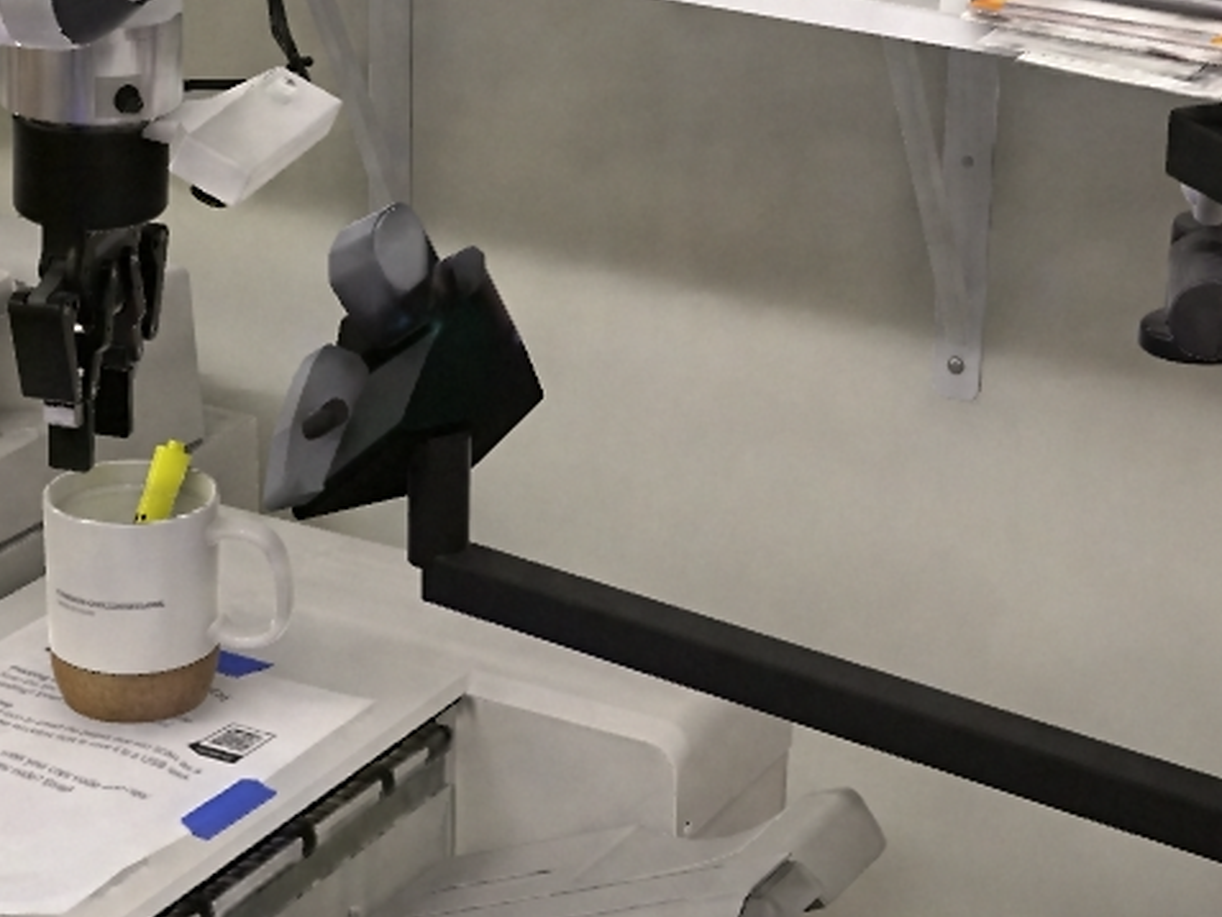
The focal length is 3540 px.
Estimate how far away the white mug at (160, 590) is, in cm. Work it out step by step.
Physical size ≈ 12.6 cm
Opposite edges: (46, 596), (294, 585)
Size in the image = √((294 - 46)² + (596 - 585)²) = 248 px
Depth = focal length × physical size / size in the image = 3540 × 12.6 / 248 = 179.9 cm
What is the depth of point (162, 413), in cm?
209.7
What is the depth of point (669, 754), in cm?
182.5
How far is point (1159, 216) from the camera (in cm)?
196.8
